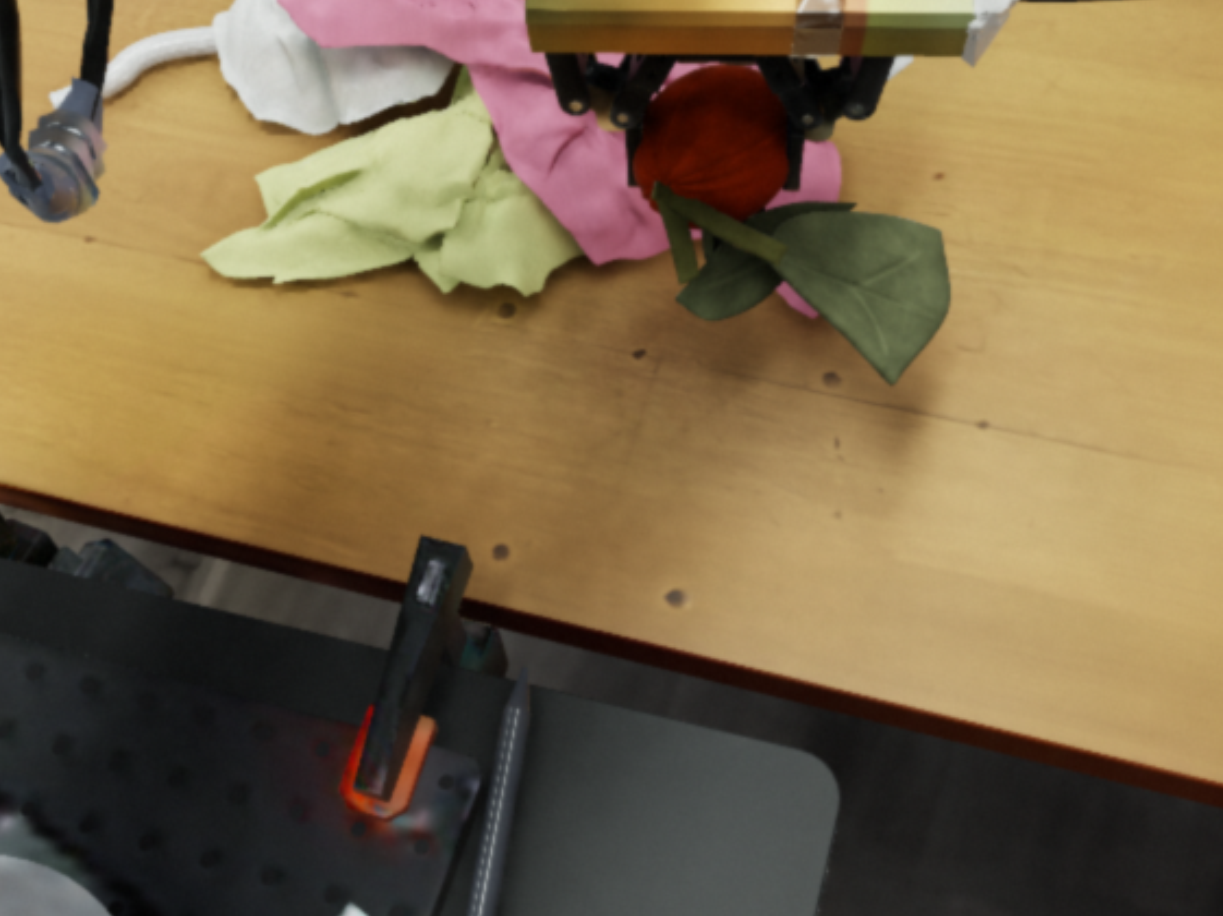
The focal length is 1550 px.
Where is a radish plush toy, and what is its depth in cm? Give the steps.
Pixel: (731, 121)
Opposite edges: (643, 120), (914, 359)
Span in the image = √((914 - 643)² + (359 - 120)²) = 361 px
True span ≈ 14.6 cm
Distance from the camera = focal length · true span / span in the image = 1550 · 14.6 / 361 = 62.7 cm
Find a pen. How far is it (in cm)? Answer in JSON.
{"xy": [513, 729], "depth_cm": 59.5}
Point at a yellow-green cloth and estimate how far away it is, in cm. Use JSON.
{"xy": [424, 203], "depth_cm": 74.3}
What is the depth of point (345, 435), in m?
0.718
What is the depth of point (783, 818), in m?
0.578
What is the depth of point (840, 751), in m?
1.532
